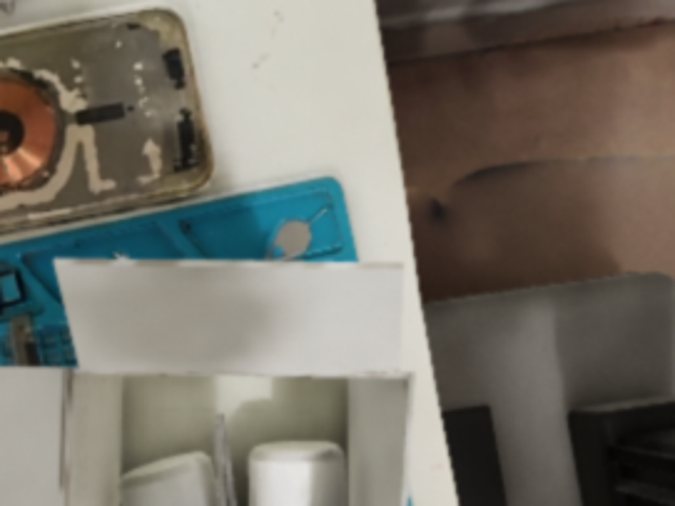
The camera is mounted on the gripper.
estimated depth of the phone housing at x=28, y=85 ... 27.8 cm
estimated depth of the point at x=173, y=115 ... 28.8 cm
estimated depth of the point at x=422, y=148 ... 115.9 cm
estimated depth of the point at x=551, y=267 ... 115.8 cm
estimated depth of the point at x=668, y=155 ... 122.0 cm
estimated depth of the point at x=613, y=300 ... 96.0 cm
